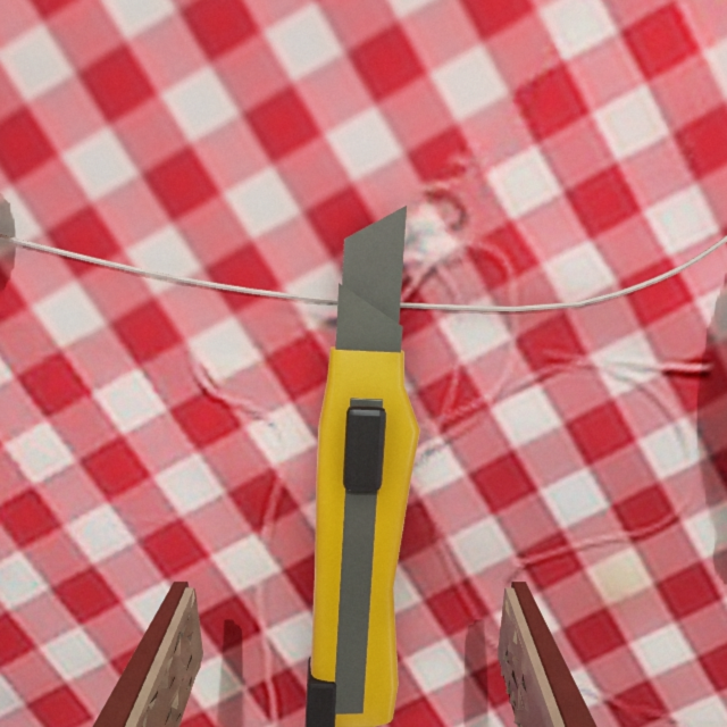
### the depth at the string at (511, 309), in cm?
The camera is 16.7cm from the string at (511, 309).

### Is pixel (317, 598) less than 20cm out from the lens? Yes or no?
yes

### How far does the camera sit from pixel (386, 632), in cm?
Roughly 17.1cm.

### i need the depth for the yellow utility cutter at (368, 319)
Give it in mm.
Around 159mm.

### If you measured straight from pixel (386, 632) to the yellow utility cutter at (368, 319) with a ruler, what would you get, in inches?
Looks like 4.0in.

